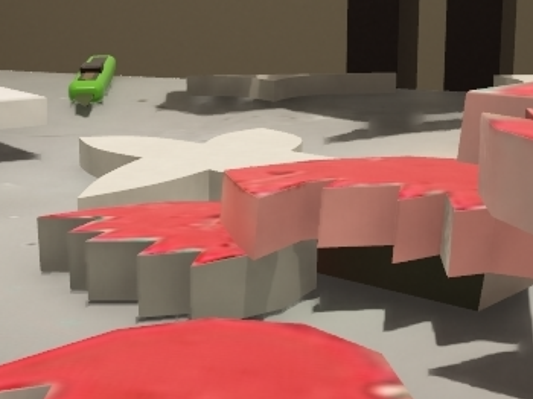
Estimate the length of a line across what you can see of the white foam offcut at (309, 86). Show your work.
True size ≈ 9.3 cm
Edges: (187, 89), (395, 85)
Size in the image = √((395 - 187)² + (89 - 85)²) = 208 px
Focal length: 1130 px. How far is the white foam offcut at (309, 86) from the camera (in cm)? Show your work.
Depth = focal length · true size / size in the image = 1130 · 9.3 / 208 = 50.5 cm
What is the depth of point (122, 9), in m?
2.116
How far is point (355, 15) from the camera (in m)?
1.079
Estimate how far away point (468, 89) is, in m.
1.046
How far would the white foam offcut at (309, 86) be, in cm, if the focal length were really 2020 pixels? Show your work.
Depth = focal length · true size / size in the image = 2020 · 9.3 / 208 = 90.3 cm
